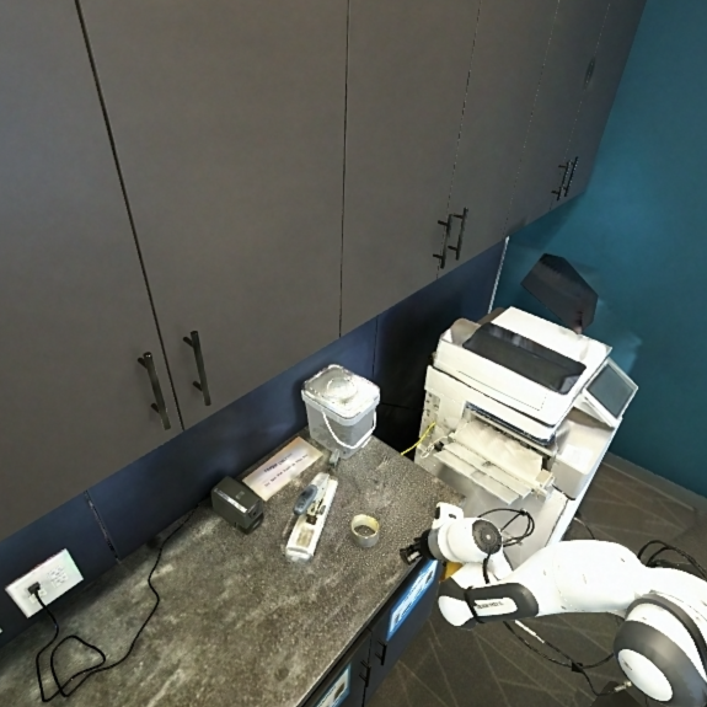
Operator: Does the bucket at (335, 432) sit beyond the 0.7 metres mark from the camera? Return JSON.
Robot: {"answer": true}
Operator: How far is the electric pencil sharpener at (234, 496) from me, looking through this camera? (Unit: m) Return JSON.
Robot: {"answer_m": 1.41}
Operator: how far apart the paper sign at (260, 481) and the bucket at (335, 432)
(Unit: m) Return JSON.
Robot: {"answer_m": 0.30}
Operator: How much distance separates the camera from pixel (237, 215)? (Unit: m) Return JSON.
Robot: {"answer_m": 0.75}
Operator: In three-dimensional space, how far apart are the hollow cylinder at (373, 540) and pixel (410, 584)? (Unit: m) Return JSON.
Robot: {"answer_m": 0.25}
